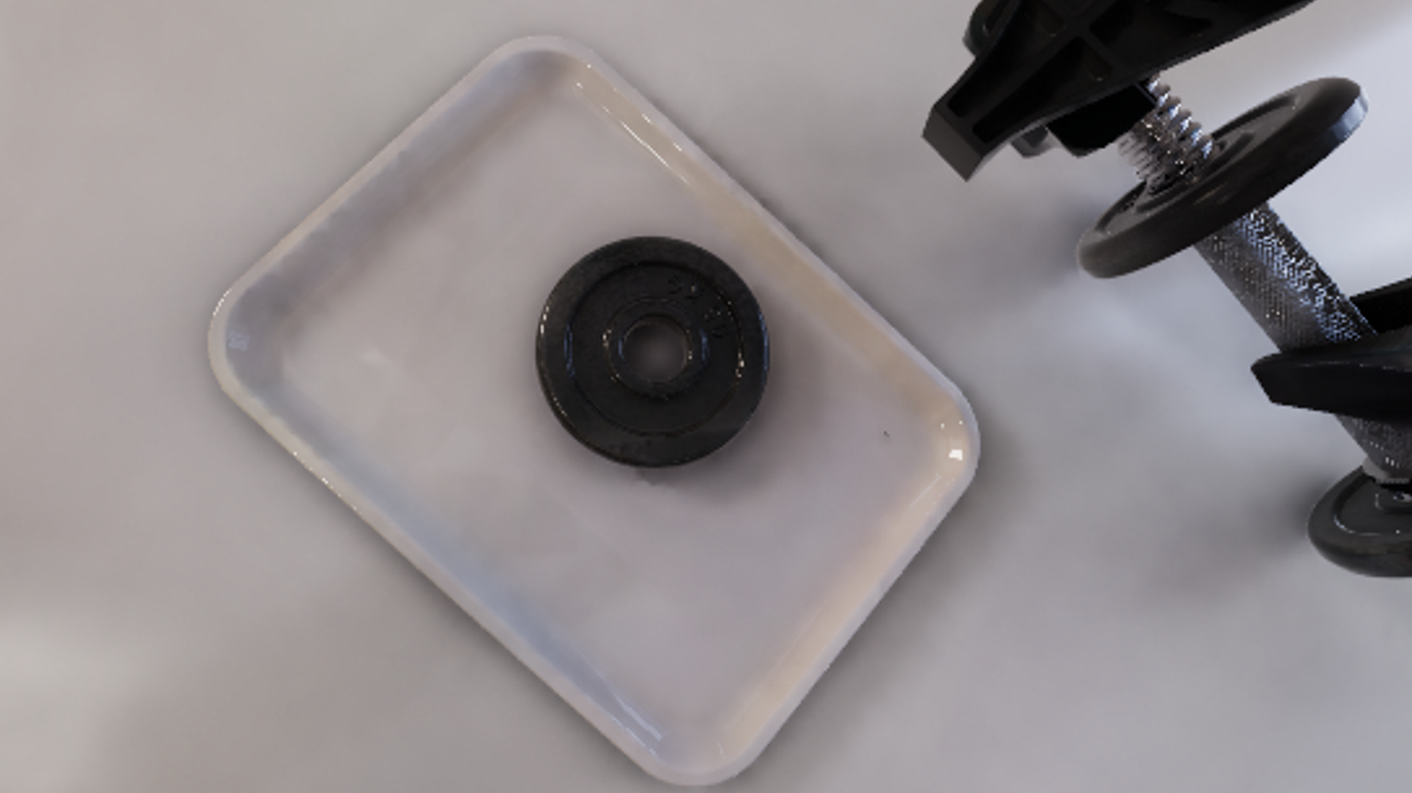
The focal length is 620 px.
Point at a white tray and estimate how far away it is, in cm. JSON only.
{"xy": [685, 622], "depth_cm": 24.4}
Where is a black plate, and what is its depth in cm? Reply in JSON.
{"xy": [661, 295], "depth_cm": 24.5}
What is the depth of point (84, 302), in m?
0.234
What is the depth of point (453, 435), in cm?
24.1
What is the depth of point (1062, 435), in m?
0.278
